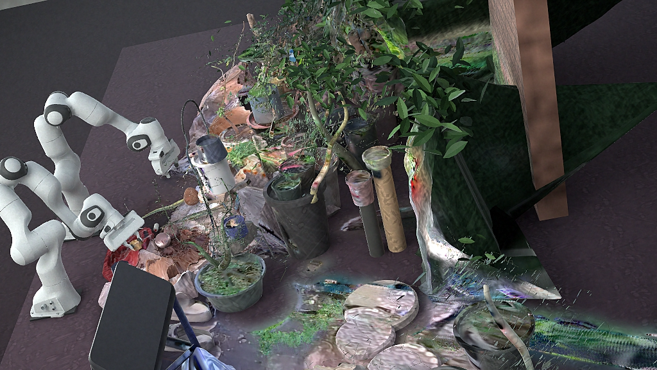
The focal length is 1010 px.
[INFO] depth reading for pixel (222,277): 13.7 ft
[INFO] depth of pixel (229,279): 13.7 ft
[INFO] camera range to the wide grey pot at pixel (224,281): 13.7 ft
[INFO] measured depth of pixel (416,58): 13.4 ft
[INFO] pixel (97,214) z distance from camera: 14.5 ft
[INFO] pixel (26,290) depth (from camera): 15.2 ft
[INFO] pixel (276,241) depth estimate: 14.7 ft
[INFO] lens-to-pixel (230,177) distance: 13.8 ft
